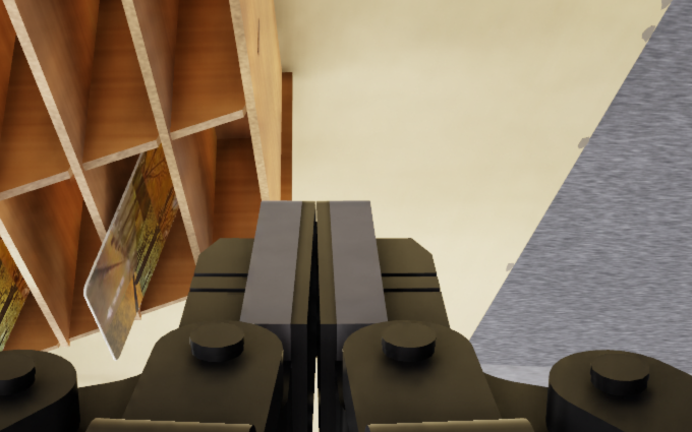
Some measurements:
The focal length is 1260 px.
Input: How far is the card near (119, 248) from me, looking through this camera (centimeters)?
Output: around 38.5 centimeters
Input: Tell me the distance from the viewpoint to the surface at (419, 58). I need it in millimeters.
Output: around 472 millimeters
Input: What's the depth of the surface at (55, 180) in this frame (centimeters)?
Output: around 34.5 centimeters
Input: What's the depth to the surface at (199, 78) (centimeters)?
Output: around 35.7 centimeters
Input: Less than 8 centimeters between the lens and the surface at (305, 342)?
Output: no
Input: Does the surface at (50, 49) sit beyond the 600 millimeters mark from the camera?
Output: no
